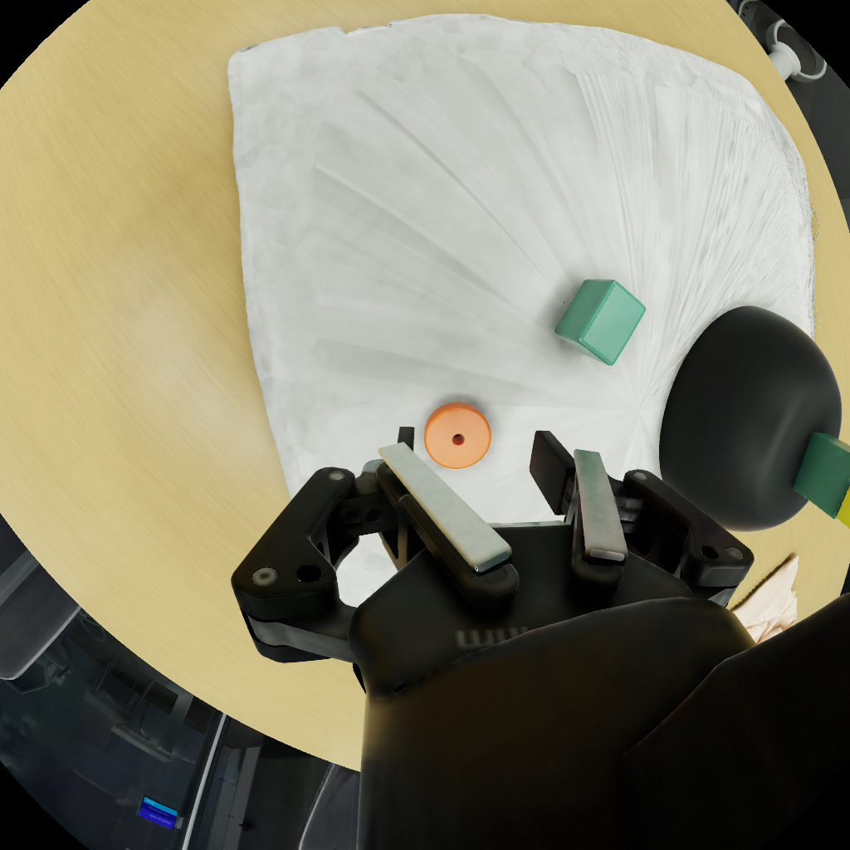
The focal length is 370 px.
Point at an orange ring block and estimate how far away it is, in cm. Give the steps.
Pixel: (468, 415)
Endpoints: (426, 450), (487, 420)
Size in the image = √((487 − 426)² + (450 − 420)²) = 68 px
Physical size ≈ 3.6 cm
Distance = focal length × physical size / size in the image = 370 × 3.6 / 68 = 19.6 cm
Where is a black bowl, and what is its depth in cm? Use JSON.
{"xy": [754, 407], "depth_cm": 14.8}
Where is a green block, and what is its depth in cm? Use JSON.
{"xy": [828, 466], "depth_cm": 12.0}
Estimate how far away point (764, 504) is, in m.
0.154
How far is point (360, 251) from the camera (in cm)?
17.1
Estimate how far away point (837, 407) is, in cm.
13.2
